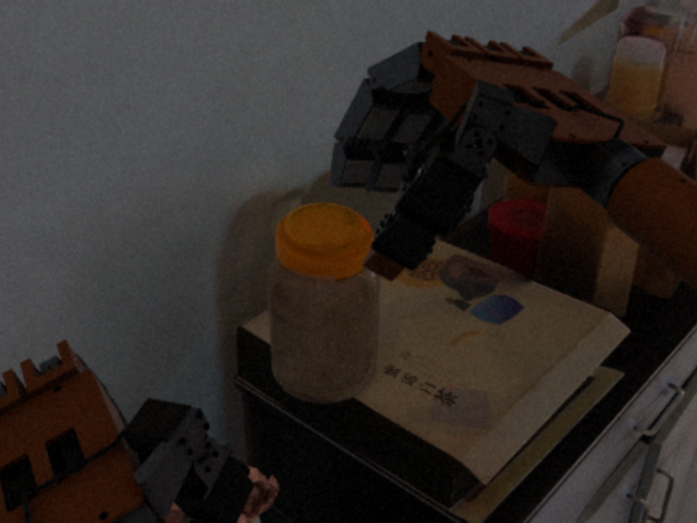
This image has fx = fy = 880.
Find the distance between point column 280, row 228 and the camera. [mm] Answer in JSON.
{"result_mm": 794}
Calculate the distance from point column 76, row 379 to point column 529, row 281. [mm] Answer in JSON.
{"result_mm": 615}
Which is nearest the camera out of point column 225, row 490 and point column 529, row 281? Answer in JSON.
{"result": "point column 225, row 490"}
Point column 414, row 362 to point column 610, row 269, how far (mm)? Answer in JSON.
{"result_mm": 291}
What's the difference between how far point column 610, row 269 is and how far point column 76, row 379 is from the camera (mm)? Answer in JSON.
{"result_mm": 496}
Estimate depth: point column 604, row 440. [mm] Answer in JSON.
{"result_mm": 955}
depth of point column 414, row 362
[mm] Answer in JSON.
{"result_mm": 890}
